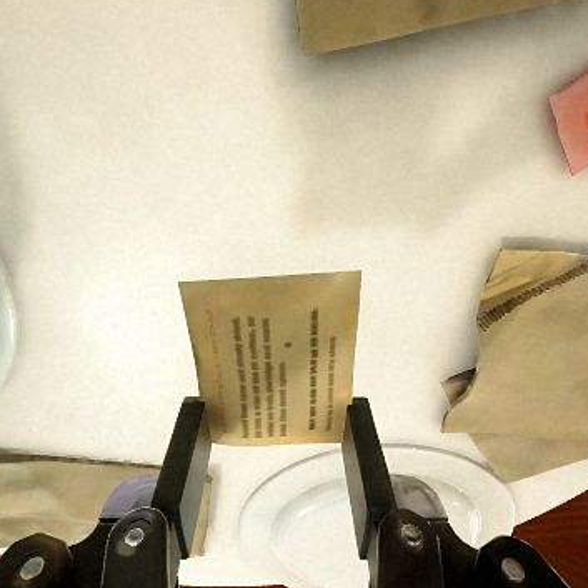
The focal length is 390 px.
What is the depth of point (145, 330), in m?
0.191
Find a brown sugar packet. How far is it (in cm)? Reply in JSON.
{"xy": [274, 328], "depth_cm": 10.1}
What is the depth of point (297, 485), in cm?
24.6
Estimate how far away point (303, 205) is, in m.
0.159
